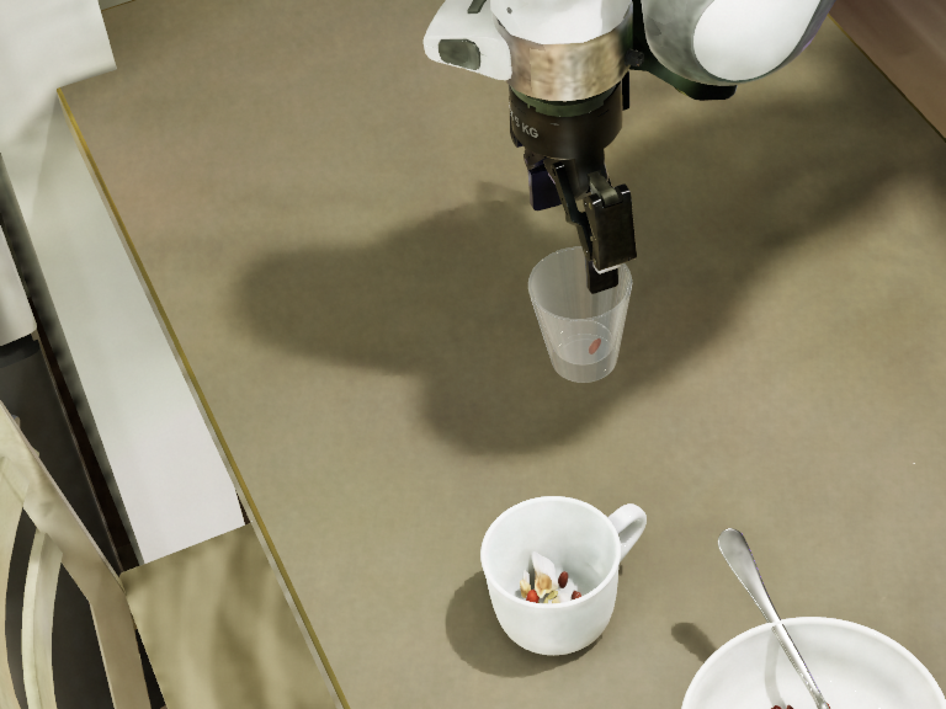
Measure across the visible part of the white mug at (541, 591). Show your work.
Physical span ≈ 10.4 cm
Edge pixels: (521, 646), (576, 499)
Apparent span = √((576 − 521)² + (646 − 499)²) = 157 px
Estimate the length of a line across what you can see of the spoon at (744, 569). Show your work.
Physical span ≈ 6.5 cm
Edge pixels: (725, 529), (771, 622)
Apparent span = √((771 − 725)² + (622 − 529)²) = 104 px
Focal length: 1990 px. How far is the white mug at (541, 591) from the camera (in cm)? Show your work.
Depth = focal length × physical span / apparent span = 1990 × 10.4 / 157 = 131.8 cm
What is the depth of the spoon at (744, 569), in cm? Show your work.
Depth = focal length × physical span / apparent span = 1990 × 6.5 / 104 = 124.4 cm
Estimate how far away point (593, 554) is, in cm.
135.2
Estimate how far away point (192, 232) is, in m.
1.64
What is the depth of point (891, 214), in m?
1.59
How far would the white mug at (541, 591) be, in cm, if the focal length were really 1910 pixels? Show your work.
Depth = focal length × physical span / apparent span = 1910 × 10.4 / 157 = 126.5 cm
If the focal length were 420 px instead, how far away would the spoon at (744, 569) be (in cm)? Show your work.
Depth = focal length × physical span / apparent span = 420 × 6.5 / 104 = 26.2 cm
